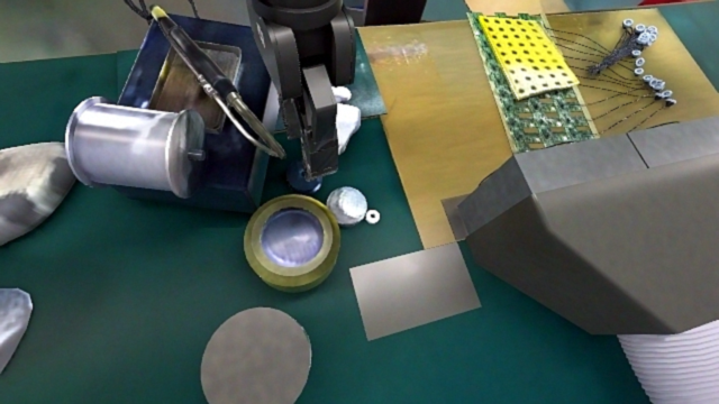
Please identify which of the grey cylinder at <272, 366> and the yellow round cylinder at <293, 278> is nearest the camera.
grey cylinder
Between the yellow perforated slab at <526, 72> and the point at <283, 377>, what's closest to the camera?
point at <283, 377>
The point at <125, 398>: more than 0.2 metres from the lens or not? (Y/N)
Y
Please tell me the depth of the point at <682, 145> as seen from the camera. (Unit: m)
0.312
